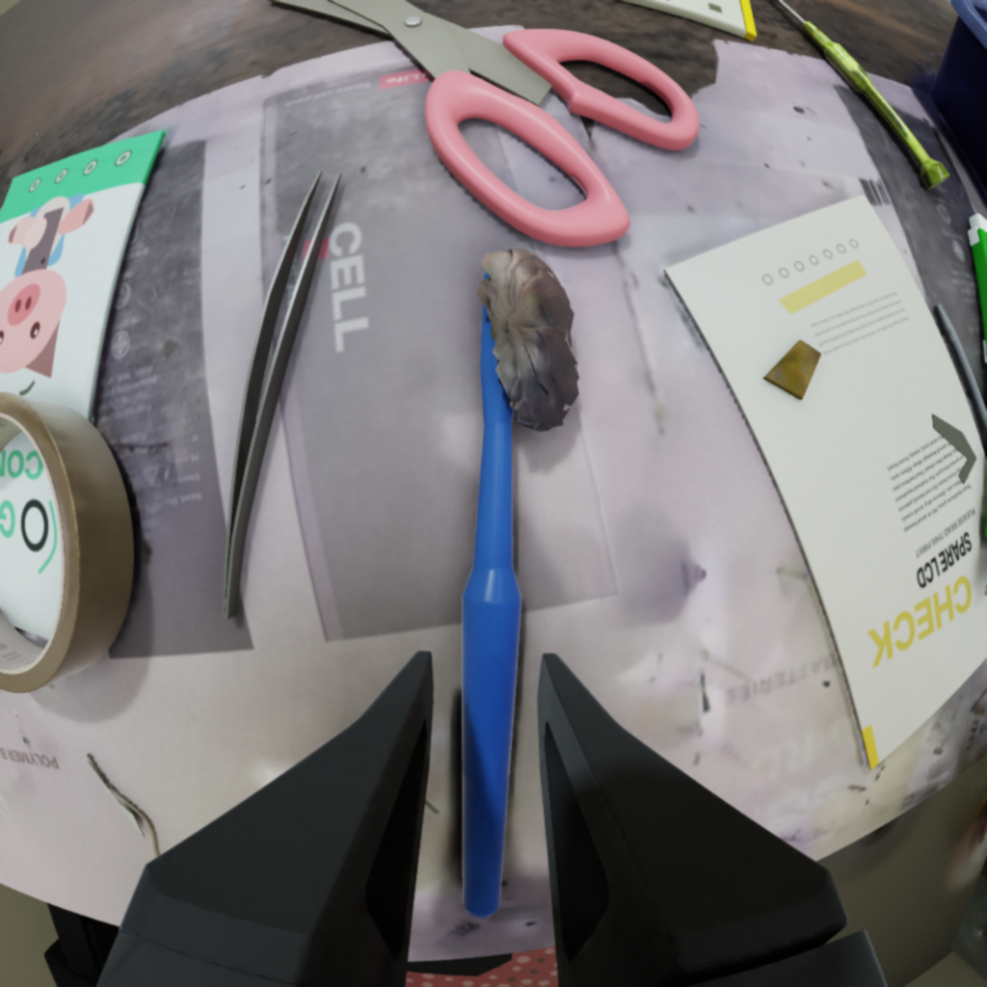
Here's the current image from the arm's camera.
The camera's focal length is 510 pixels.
(1) The surface at (640, 537) is the target. How far do I shift sideways and vertically to align?
Solution: Right: 42 millimeters / up: 13 millimeters
(2) left or right to line up w/ the pink scissors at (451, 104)?
Solution: Left
(3) How far apart are the fingertips and the blue brush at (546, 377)?
Solution: About 68 millimeters
(4) Give the distance from the end effector fingertips to the brown packing tape roll.
Solution: About 109 millimeters
(5) How much farther forward along the approach axis is the white paper leaflet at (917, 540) than the fingertips?
Solution: About 35 millimeters
